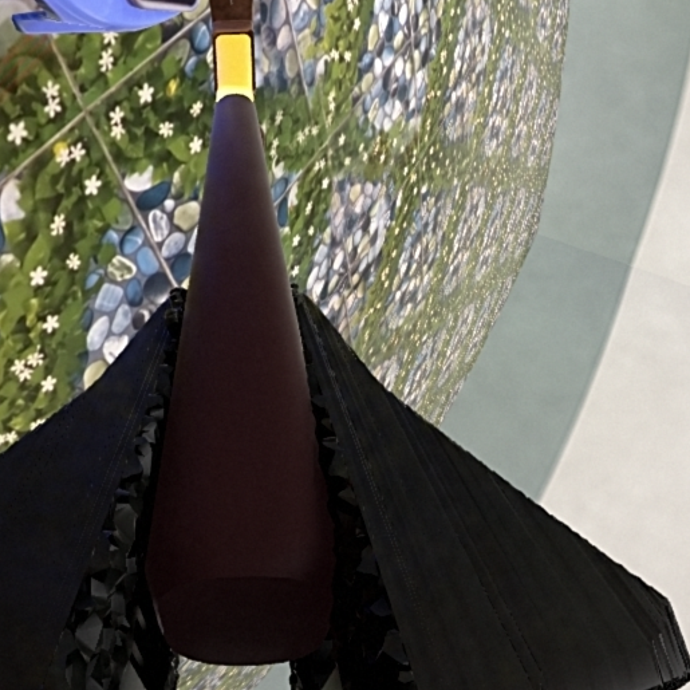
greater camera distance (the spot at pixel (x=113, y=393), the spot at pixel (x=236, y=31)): The spot at pixel (x=236, y=31).
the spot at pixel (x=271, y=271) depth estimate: 0.086 m.
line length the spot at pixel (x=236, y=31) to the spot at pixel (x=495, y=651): 0.274 m.
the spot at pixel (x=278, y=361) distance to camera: 0.069 m.
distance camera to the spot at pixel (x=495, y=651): 0.036 m.
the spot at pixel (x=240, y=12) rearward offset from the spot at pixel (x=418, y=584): 0.221 m.
